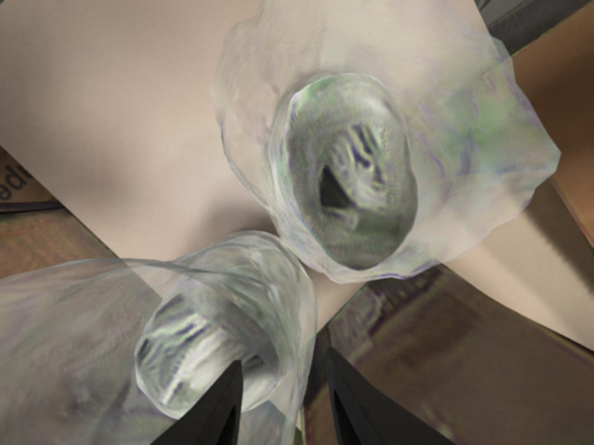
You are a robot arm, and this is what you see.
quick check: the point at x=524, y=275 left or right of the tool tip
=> Right, that's it.
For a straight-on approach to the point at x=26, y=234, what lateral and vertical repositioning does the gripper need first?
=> Shift it 20.9 cm left and 3.0 cm up.
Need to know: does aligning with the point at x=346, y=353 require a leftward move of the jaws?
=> no
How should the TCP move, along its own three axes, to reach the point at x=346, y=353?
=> Move 5.7 cm right, 8.4 cm down and 9.9 cm forward.
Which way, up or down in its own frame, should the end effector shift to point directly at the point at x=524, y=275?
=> For pointing at the point at x=524, y=275, the required vertical shift in the end effector's frame is down.
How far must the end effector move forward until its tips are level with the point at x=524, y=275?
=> Something like 14.9 cm.
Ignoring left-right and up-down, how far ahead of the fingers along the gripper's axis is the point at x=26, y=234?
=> Estimated 11.4 cm.
